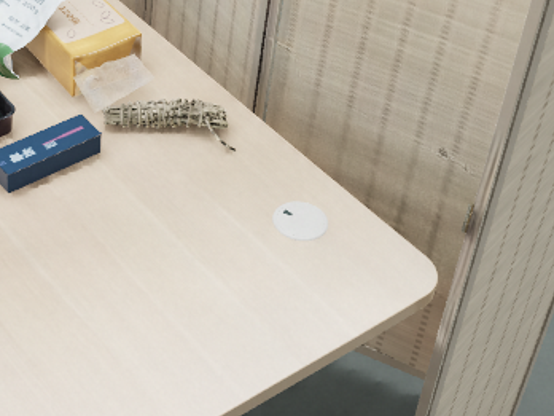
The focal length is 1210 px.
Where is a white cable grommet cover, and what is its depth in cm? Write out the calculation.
Pixel: (296, 214)
Edges: (272, 220), (327, 220)
Span in the image = 327 - 272 = 55 px
Actual span ≈ 7.7 cm
Distance from the camera = focal length · actual span / span in the image = 1210 · 7.7 / 55 = 169.4 cm
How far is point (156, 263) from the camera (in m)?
1.626
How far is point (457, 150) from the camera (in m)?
2.059
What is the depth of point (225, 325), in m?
1.544
